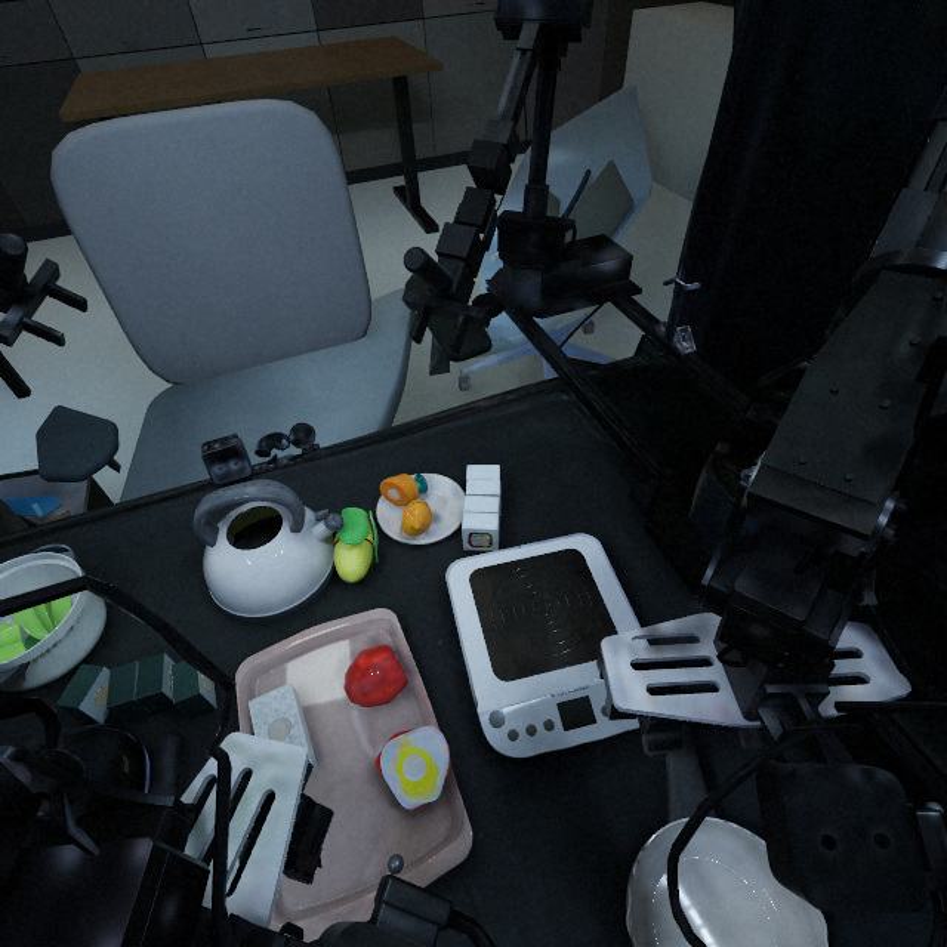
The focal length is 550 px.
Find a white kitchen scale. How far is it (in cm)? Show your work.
Location: (531, 650)
Opposite edges: (528, 543), (576, 745)
Apparent span = √((576 - 528)² + (745 - 543)²) = 208 px
True span ≈ 18.1 cm
Depth = focal length · true span / apparent span = 550 · 18.1 / 208 = 47.9 cm
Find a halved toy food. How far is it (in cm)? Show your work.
Location: (404, 762)
Opposite edges: (386, 781), (449, 749)
Apparent span = √((449 - 386)² + (781 - 749)²) = 71 px
True span ≈ 5.1 cm
Depth = focal length · true span / apparent span = 550 · 5.1 / 71 = 39.5 cm
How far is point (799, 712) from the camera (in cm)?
24.2
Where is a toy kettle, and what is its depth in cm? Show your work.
Location: (261, 557)
Opposite edges: (202, 563), (331, 535)
Apparent span = √((331 - 202)² + (563 - 535)²) = 132 px
True span ≈ 12.0 cm
Depth = focal length · true span / apparent span = 550 · 12.0 / 132 = 50.0 cm
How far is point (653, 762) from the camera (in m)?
0.434
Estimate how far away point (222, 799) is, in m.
0.191
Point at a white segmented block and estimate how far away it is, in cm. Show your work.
Location: (484, 527)
Opposite edges: (480, 511), (480, 550)
Apparent span = 550 - 511 = 39 px
True span ≈ 4.2 cm
Depth = focal length · true span / apparent span = 550 · 4.2 / 39 = 59.2 cm
